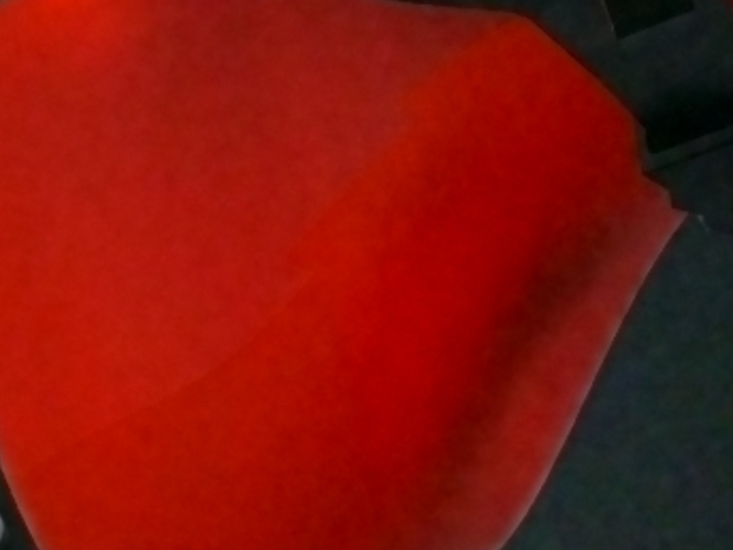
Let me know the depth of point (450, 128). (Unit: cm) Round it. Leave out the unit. 15
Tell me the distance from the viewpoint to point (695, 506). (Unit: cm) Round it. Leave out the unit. 40
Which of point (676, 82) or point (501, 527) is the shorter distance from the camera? point (676, 82)
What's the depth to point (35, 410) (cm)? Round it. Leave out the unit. 17
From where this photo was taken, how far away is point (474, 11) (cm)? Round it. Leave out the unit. 15
